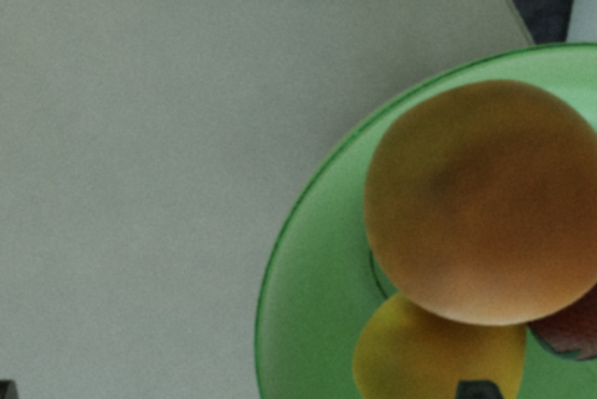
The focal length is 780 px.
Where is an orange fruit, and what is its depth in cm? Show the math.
Position in the image: (487, 246)
Edges: (493, 79), (493, 325)
Size in the image = 325 − 79 = 246 px
Real size ≈ 6.7 cm
Depth = focal length × real size ÷ size in the image = 780 × 6.7 ÷ 246 = 21.2 cm
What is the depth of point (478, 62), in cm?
18.1
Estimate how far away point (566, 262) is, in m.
0.20
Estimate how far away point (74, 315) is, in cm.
29.7
